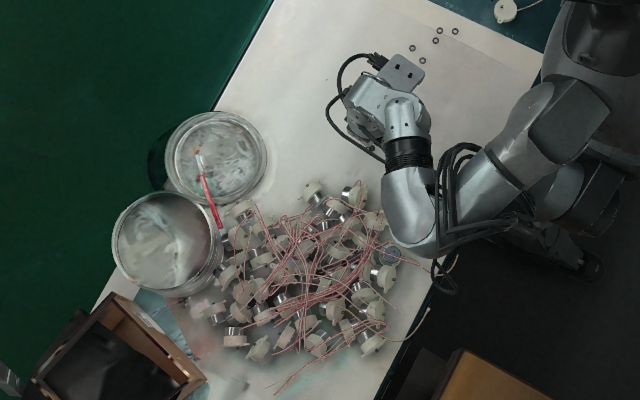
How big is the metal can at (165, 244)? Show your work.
Actual size ≈ 15.4 cm
Endpoints: (127, 206), (206, 285)
Apparent size = √((206 - 127)² + (285 - 206)²) = 112 px
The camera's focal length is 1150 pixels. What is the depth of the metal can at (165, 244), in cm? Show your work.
Depth = focal length × actual size / apparent size = 1150 × 15.4 / 112 = 158.1 cm
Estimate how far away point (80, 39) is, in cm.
165.1
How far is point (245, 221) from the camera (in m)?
1.565
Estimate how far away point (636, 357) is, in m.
2.236
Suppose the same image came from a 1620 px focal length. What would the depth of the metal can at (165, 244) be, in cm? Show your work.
Depth = focal length × actual size / apparent size = 1620 × 15.4 / 112 = 222.8 cm
